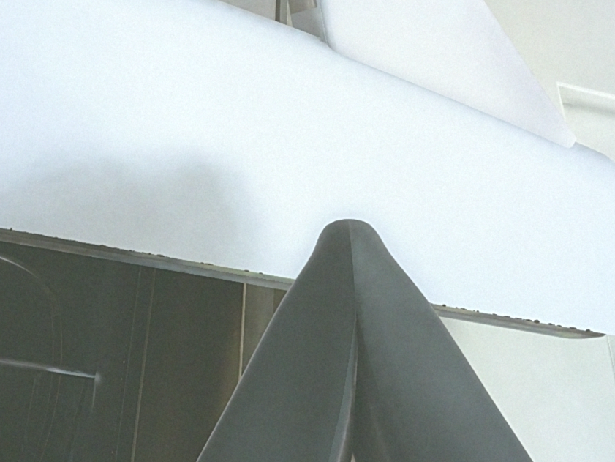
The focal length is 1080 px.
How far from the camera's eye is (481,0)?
186 mm

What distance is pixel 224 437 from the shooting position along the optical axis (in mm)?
115

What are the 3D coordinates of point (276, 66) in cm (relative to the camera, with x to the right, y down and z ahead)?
(-0.5, -2.7, 17.7)

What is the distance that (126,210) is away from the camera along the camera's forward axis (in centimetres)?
17.5

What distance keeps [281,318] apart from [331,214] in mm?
55

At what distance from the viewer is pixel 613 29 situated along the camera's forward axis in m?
0.454

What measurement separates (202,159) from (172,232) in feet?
0.043

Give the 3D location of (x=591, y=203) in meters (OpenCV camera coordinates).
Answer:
(0.050, -0.005, 0.191)

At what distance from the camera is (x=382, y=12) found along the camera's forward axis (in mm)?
182

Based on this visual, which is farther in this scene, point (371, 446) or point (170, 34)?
point (170, 34)

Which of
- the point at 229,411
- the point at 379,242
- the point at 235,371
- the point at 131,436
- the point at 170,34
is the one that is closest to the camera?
the point at 229,411

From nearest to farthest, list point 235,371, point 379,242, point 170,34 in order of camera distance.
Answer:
point 379,242, point 170,34, point 235,371

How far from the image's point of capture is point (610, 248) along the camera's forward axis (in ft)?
0.632

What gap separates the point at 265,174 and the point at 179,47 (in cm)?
2.5

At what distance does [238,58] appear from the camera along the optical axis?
0.175 metres

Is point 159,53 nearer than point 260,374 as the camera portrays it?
No

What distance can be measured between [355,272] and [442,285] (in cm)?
5.4

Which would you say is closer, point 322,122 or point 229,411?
point 229,411

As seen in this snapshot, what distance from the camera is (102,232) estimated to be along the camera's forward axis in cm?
17.5

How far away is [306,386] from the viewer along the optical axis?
120 mm

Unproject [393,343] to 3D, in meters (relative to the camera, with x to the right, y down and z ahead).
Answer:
(0.010, 0.013, 0.125)

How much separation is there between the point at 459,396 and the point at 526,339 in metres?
0.226

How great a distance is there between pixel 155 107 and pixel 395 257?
4.8 centimetres
